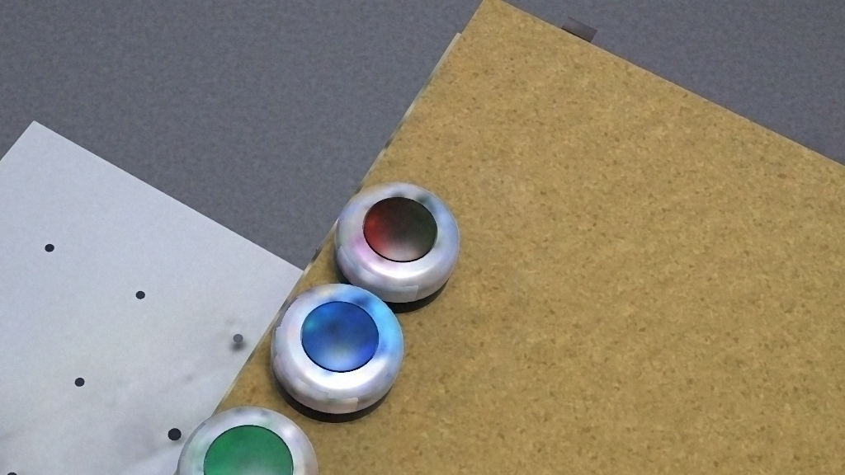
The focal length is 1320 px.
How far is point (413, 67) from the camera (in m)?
2.39
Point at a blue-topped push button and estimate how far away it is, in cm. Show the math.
Position in the image: (318, 396)
Endpoints: (337, 283), (337, 423)
Apparent size = 423 - 283 = 140 px
Real size: about 7.6 cm
Depth = focal length * real size / apparent size = 1320 * 7.6 / 140 = 71.7 cm
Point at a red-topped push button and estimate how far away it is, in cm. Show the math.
Position in the image: (400, 291)
Endpoints: (341, 212), (450, 274)
Apparent size = sqrt((450 - 341)^2 + (274 - 212)^2) = 125 px
Real size: about 7.1 cm
Depth = focal length * real size / apparent size = 1320 * 7.1 / 125 = 75.0 cm
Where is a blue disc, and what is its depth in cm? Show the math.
Position in the image: (328, 326)
Endpoints: (302, 337), (377, 337)
Apparent size = 377 - 302 = 75 px
Real size: about 4.0 cm
Depth = focal length * real size / apparent size = 1320 * 4.0 / 75 = 70.4 cm
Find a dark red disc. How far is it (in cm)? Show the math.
Position in the image: (410, 229)
Endpoints: (364, 221), (434, 239)
Apparent size = sqrt((434 - 364)^2 + (239 - 221)^2) = 72 px
Real size: about 4.1 cm
Depth = focal length * real size / apparent size = 1320 * 4.1 / 72 = 75.2 cm
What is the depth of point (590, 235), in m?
0.81
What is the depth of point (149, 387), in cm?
115.4
